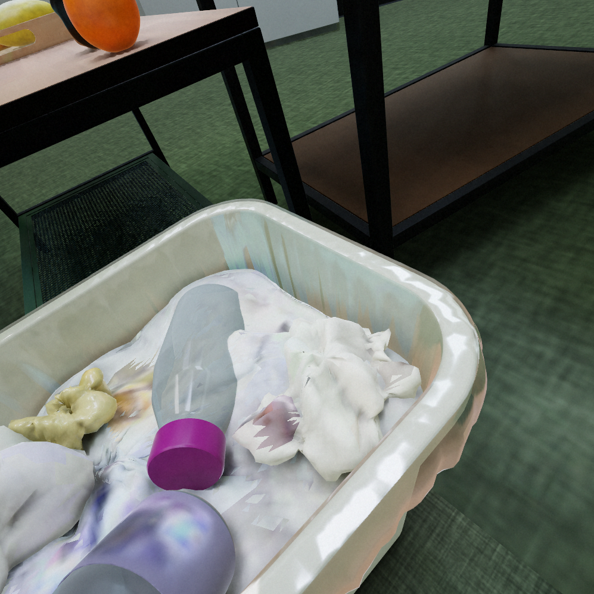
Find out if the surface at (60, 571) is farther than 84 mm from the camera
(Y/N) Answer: Y
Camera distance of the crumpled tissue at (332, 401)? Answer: about 153 mm
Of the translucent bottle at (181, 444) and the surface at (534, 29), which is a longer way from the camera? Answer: the surface at (534, 29)
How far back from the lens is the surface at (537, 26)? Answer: about 1463 mm
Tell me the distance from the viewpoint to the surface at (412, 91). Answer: about 901 mm
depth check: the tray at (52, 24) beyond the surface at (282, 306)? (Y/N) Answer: Y
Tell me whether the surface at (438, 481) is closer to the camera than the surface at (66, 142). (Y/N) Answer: Y
